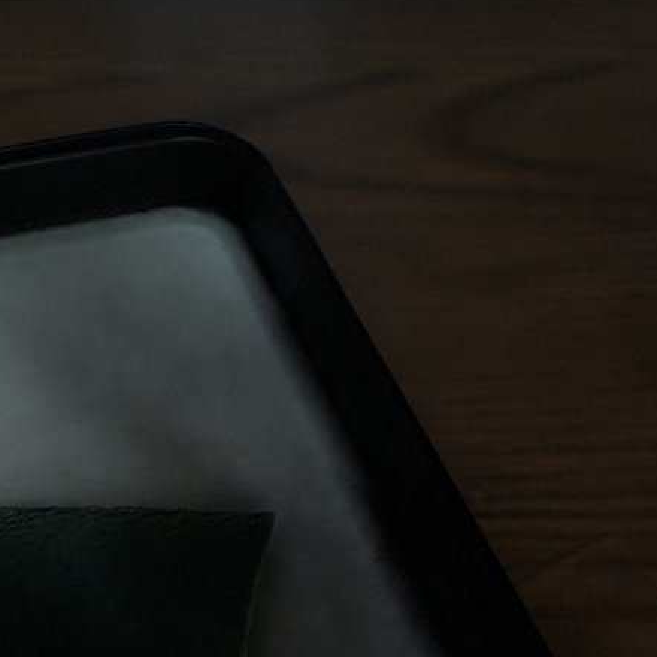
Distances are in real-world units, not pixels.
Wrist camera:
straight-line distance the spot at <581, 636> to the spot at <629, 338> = 99 mm
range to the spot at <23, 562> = 144 mm
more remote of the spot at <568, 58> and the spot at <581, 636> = the spot at <568, 58>
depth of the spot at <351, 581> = 170 mm
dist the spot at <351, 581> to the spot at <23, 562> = 68 mm
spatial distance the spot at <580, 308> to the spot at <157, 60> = 181 mm
